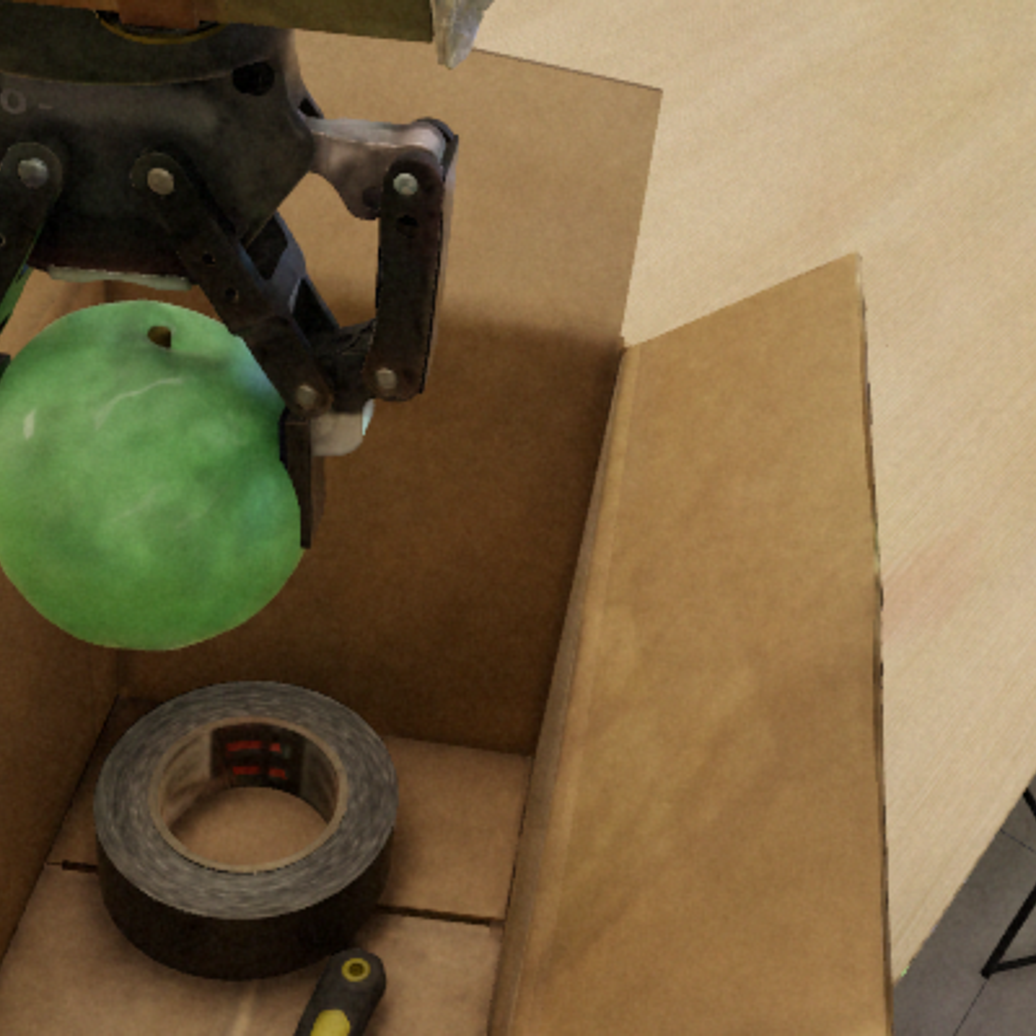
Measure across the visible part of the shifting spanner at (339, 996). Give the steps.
Real size ~ 2.6 cm
Opposite edges: (316, 986), (372, 1012)
Size in pixels = sqrt((372 - 316)**2 + (1012 - 986)**2) = 62 px
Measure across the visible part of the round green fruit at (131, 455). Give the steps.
Real size ~ 8.1 cm
Opposite edges: (109, 303), (160, 649)
Size in pixels = sqrt((160 - 109)**2 + (649 - 303)**2) = 350 px
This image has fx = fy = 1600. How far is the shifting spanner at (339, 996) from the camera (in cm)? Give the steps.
Depth = focal length * real size / size in pixels = 1600 * 2.6 / 62 = 67.1 cm
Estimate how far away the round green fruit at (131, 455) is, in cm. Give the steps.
Depth = focal length * real size / size in pixels = 1600 * 8.1 / 350 = 37.0 cm
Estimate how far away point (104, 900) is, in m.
0.685
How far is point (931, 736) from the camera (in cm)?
87.9
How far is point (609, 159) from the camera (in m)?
0.626
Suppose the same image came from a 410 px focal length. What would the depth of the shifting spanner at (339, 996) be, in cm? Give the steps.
Depth = focal length * real size / size in pixels = 410 * 2.6 / 62 = 17.2 cm
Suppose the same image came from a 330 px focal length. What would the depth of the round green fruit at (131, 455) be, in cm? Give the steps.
Depth = focal length * real size / size in pixels = 330 * 8.1 / 350 = 7.6 cm
